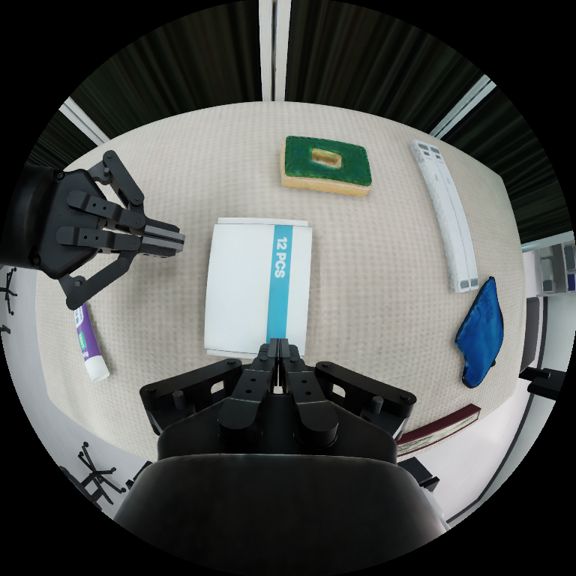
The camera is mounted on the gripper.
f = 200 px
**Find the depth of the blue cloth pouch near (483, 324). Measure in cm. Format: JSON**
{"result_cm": 21.0}

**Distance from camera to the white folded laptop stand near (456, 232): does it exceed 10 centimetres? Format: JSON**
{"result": true}

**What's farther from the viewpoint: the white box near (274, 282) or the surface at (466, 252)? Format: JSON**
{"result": "surface at (466, 252)"}

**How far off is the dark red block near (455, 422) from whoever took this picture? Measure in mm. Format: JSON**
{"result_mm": 193}

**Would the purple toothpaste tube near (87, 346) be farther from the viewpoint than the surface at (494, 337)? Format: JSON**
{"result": false}

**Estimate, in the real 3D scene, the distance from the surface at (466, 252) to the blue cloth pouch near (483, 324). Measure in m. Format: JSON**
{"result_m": 0.122}

